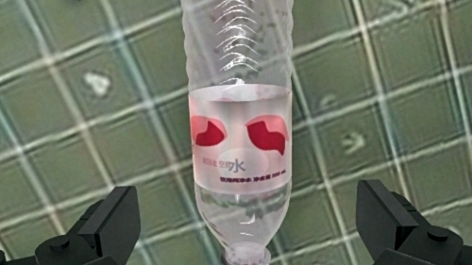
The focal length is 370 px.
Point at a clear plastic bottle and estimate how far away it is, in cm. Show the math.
Position in the image: (248, 152)
Edges: (188, 78), (290, 78)
Span in pixels = 290 - 188 = 102 px
Actual span: about 5.4 cm
Distance = focal length * actual span / span in pixels = 370 * 5.4 / 102 = 19.6 cm
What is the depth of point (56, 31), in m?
0.24
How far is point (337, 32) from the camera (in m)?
0.24
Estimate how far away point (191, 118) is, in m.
0.21
